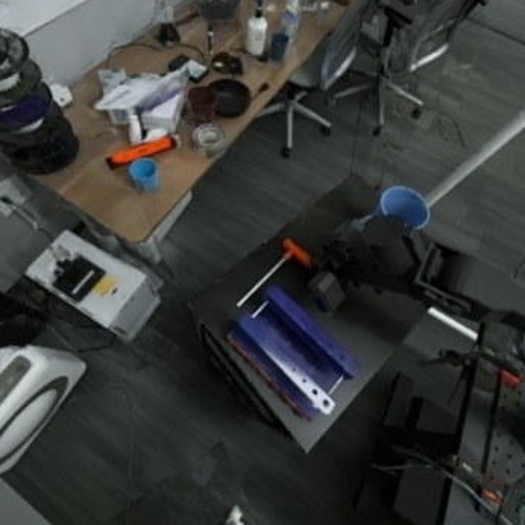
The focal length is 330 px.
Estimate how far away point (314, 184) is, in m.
1.974
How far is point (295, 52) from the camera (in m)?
1.391
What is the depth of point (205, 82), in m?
1.253
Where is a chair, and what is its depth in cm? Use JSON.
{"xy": [404, 32], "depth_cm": 195.4}
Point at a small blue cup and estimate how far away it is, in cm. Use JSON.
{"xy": [140, 170], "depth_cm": 99.1}
